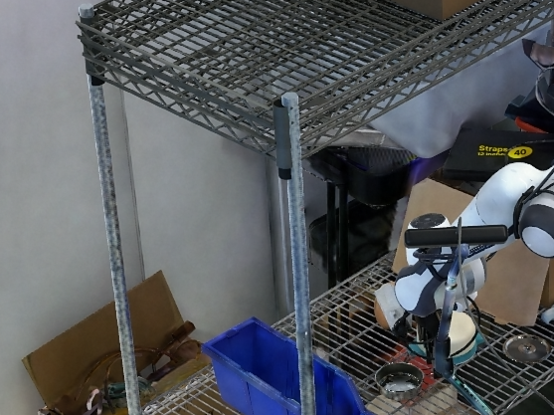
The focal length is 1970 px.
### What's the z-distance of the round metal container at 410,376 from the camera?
3.99 m

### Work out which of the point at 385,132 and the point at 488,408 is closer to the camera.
The point at 488,408

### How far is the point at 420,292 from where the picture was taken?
3.64 m

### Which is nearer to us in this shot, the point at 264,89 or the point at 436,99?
The point at 264,89

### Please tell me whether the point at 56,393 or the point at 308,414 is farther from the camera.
The point at 56,393

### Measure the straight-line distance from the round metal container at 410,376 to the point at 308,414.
0.58 m

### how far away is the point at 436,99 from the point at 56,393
1.12 m

